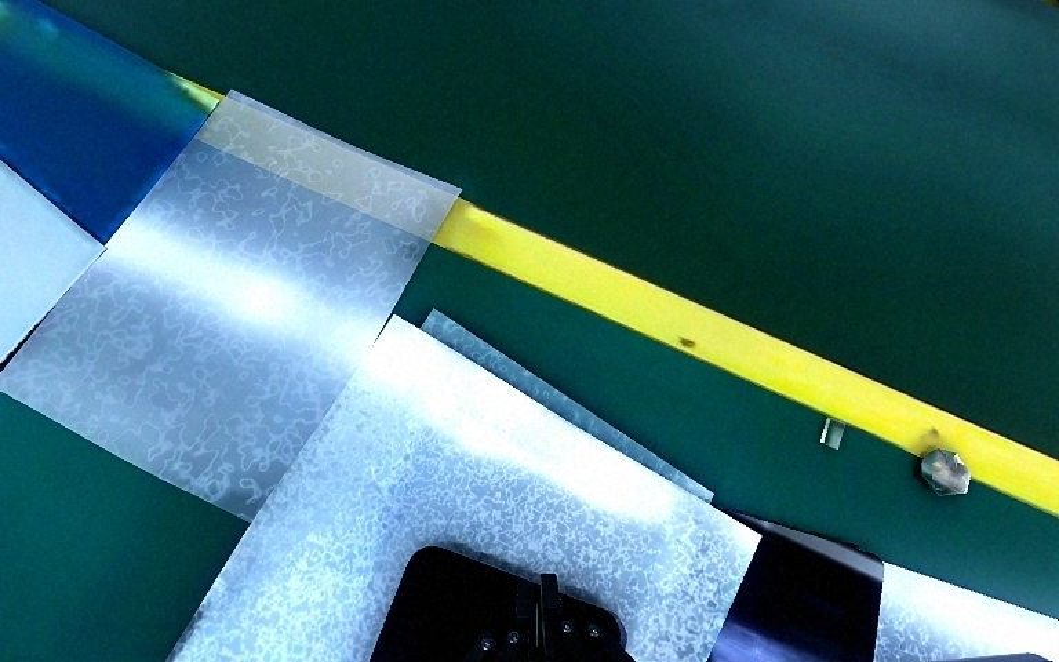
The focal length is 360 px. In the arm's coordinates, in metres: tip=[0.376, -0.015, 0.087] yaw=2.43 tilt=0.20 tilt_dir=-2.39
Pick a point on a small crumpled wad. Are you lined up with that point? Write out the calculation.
Small crumpled wad: pixel (949, 472)
Going straight down, the gripper lands at: (532, 551)
Offset right in the image ≈ 0.283 m
Offset up in the image ≈ 0.029 m
Image right, in the arm's axes = (cos(yaw), sin(yaw)) = (cos(2.43), sin(2.43)) = (-0.757, 0.653)
Image up, in the arm's axes = (-sin(yaw), cos(yaw)) = (-0.653, -0.757)
Move = offset right · image right + offset up · image up = 0.283 · (-0.757, 0.653) + 0.029 · (-0.653, -0.757) = (-0.233, 0.163) m
Target = tip + move = (0.376, -0.015) + (-0.233, 0.163) = (0.143, 0.148) m
Distance to move = √((-0.233)² + 0.163²) = 0.284 m
Lined up (within 0.02 m)? 0.284 ≥ 0.02, so no
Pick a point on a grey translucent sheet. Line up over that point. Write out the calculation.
Grey translucent sheet: pixel (219, 411)
Going straight down, the gripper lands at: (532, 551)
Offset right in the image ≈ -0.202 m
Offset up in the image ≈ 0.082 m
Image right, in the arm's axes = (cos(yaw), sin(yaw)) = (cos(2.43), sin(2.43)) = (-0.757, 0.653)
Image up, in the arm's axes = (-sin(yaw), cos(yaw)) = (-0.653, -0.757)
Move = offset right · image right + offset up · image up = -0.202 · (-0.757, 0.653) + 0.082 · (-0.653, -0.757) = (0.099, -0.194) m
Target = tip + move = (0.376, -0.015) + (0.099, -0.194) = (0.475, -0.209) m
Distance to move = √(0.099² + (-0.194)²) = 0.218 m
Lined up already (within 0.02 m)? 0.218 ≥ 0.02, so no
